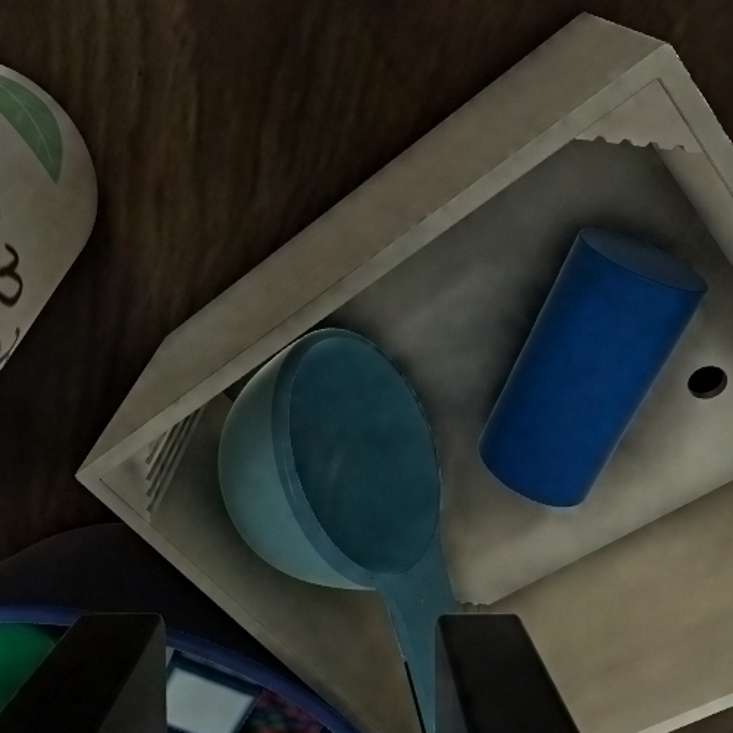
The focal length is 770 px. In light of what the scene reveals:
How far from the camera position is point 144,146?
0.183 metres

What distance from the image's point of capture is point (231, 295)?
18.8 centimetres

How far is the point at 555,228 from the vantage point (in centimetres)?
18.2

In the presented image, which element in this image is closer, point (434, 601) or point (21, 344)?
point (434, 601)

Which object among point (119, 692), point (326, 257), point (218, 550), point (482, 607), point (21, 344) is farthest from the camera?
point (482, 607)

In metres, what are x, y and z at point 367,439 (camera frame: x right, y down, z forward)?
(0.000, 0.019, 0.209)

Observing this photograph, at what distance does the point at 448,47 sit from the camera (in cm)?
16.8

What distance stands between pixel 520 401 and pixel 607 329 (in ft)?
0.091

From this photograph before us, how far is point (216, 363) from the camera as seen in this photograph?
5.70 inches

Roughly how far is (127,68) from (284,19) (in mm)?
39

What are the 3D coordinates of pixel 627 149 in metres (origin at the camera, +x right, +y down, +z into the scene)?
(0.059, -0.049, 0.172)

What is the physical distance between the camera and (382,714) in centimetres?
19.1

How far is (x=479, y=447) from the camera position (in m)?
0.195

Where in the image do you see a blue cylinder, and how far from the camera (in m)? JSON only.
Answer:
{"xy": [600, 350], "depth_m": 0.165}

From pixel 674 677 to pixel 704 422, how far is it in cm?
6.4

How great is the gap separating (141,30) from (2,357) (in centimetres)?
8.2

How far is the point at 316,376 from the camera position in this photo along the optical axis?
20.0 centimetres

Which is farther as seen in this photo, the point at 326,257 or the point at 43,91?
the point at 43,91

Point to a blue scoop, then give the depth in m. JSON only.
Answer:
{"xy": [345, 494], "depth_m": 0.207}
